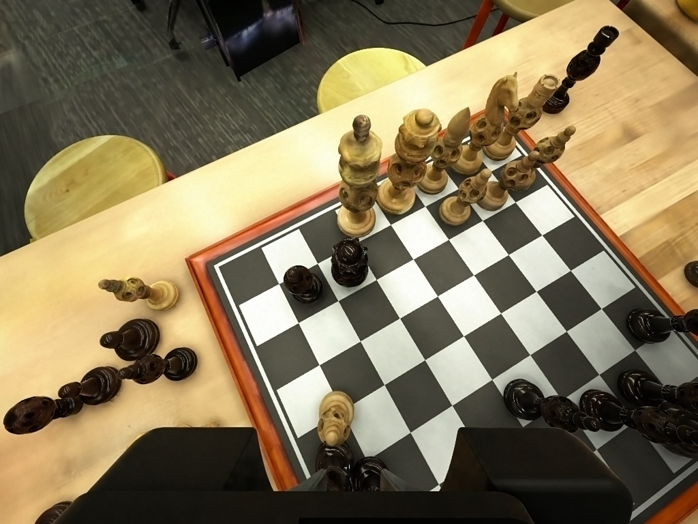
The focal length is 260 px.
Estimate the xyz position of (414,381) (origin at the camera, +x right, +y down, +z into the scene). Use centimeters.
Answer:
(5.4, 9.8, 21.8)

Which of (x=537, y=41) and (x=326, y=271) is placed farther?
(x=537, y=41)

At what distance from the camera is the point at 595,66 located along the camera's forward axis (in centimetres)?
26.1

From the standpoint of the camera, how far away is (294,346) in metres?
0.226

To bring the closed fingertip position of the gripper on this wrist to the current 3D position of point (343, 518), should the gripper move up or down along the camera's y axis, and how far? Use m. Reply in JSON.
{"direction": "up", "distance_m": 0.076}

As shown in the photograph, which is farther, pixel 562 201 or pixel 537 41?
pixel 537 41

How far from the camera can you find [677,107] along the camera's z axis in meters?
0.311

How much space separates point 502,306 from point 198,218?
30.9cm

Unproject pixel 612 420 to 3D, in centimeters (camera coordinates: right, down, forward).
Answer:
(19.3, 11.6, 19.4)

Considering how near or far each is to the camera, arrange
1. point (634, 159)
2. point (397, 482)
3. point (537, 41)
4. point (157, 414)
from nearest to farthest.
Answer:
point (397, 482)
point (157, 414)
point (634, 159)
point (537, 41)

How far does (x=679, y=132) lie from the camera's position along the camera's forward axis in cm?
30.2

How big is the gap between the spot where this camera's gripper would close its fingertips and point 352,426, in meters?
0.082

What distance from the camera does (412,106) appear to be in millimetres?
315

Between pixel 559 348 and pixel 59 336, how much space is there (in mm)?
451

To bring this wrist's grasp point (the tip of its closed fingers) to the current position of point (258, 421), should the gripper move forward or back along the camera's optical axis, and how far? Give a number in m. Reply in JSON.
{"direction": "forward", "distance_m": 0.083}

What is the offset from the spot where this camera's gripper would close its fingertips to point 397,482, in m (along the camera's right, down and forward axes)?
(0.016, -0.022, -0.029)

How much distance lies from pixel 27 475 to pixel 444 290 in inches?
15.15

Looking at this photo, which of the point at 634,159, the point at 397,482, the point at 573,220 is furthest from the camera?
the point at 634,159

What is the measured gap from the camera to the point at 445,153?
21.2 cm

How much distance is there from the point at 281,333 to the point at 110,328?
0.169 meters

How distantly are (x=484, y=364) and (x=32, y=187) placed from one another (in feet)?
3.351

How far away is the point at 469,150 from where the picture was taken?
249 millimetres

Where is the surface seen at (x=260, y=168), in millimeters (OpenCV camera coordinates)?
(-99, -105, 295)

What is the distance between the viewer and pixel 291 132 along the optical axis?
30.7cm

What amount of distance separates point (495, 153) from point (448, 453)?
0.271 meters

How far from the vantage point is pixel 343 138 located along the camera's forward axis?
15.6 centimetres

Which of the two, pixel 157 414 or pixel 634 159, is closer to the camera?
pixel 157 414
